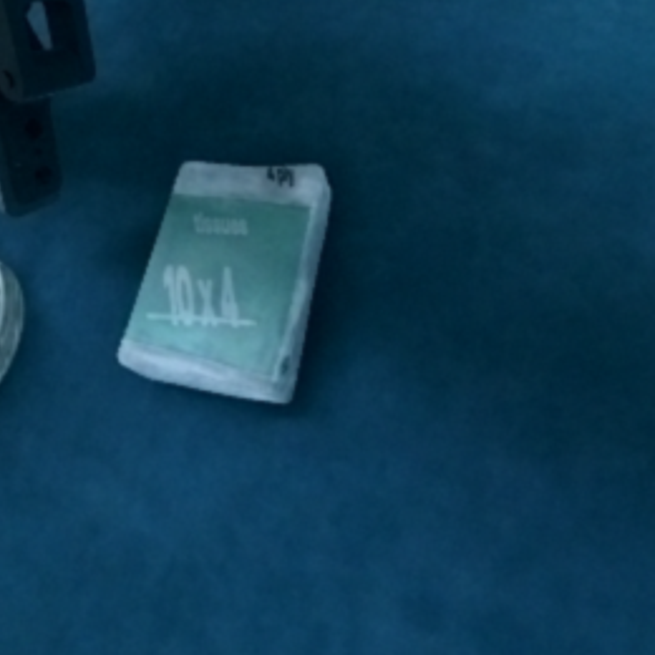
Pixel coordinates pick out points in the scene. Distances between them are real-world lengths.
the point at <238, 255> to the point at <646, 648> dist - 143 mm
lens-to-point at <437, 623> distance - 153 mm
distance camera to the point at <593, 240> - 169 mm
